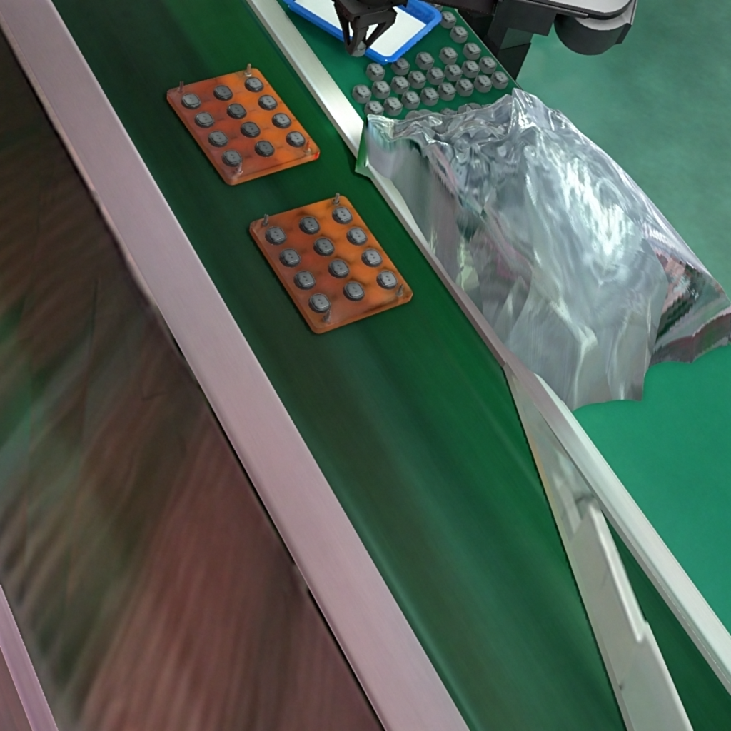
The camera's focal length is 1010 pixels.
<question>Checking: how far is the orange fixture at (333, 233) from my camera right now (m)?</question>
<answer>1.37 m</answer>
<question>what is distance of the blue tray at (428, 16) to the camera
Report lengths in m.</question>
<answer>1.66 m</answer>
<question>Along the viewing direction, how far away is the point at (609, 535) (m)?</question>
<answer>1.19 m</answer>
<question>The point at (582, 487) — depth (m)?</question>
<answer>1.22 m</answer>
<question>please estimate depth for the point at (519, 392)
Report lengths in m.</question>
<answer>1.28 m</answer>
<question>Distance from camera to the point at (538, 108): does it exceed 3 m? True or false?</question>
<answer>False</answer>
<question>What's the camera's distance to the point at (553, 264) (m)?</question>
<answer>1.28 m</answer>
